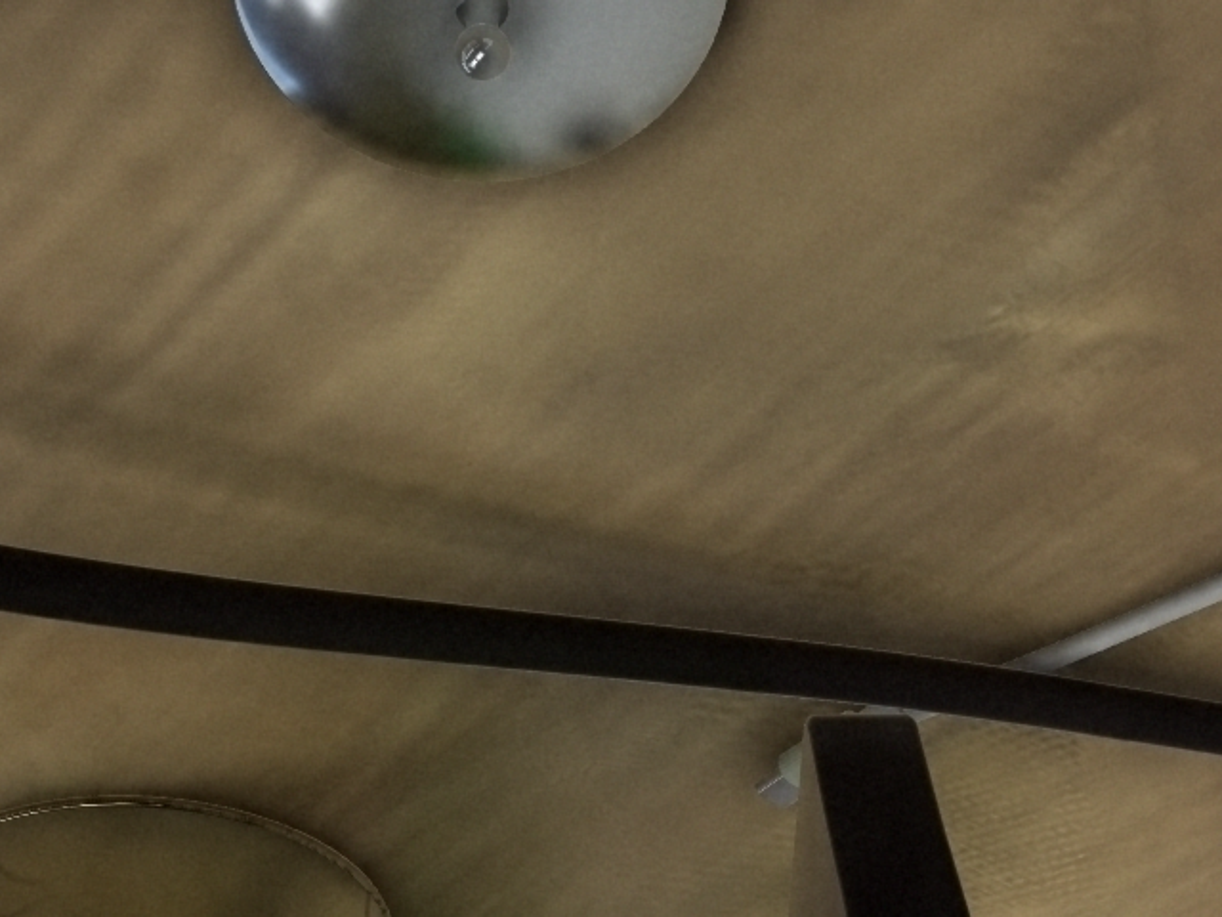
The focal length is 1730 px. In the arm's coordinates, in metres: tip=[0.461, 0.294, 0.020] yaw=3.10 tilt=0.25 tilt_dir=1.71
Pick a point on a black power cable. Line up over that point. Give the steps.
Black power cable: pixel (470, 629)
Going straight down, the gripper lands at: (347, 95)
Error right in the image ≈ 0.008 m
Error up in the image ≈ -0.082 m
Image right, in the arm's axes = (cos(yaw), sin(yaw)) = (cos(3.10), sin(3.10)) = (-0.999, 0.042)
Image up, in the arm's axes = (-sin(yaw), cos(yaw)) = (-0.042, -0.999)
Move = error right × image right + error up × image up = 0.008 × (-0.999, 0.042) + (-0.082) × (-0.042, -0.999) = (-0.005, 0.082) m
Goal = tip + move = (0.461, 0.294) + (-0.005, 0.082) = (0.456, 0.376) m
Distance to move = √((-0.005)² + 0.082²) = 0.082 m
Already lined up (within 0.02 m)? 0.082 ≥ 0.02, so no
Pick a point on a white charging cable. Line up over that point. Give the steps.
White charging cable: pixel (1152, 619)
Going straight down, the gripper lands at: (347, 95)
Error right in the image ≈ 0.110 m
Error up in the image ≈ -0.102 m
Image right, in the arm's axes = (cos(yaw), sin(yaw)) = (cos(3.10), sin(3.10)) = (-0.999, 0.042)
Image up, in the arm's axes = (-sin(yaw), cos(yaw)) = (-0.042, -0.999)
Move = error right × image right + error up × image up = 0.110 × (-0.999, 0.042) + (-0.102) × (-0.042, -0.999) = (-0.106, 0.107) m
Goal = tip + move = (0.461, 0.294) + (-0.106, 0.107) = (0.355, 0.401) m
Distance to move = √((-0.106)² + 0.107²) = 0.151 m
Already lined up (within 0.02 m)? 0.151 ≥ 0.02, so no
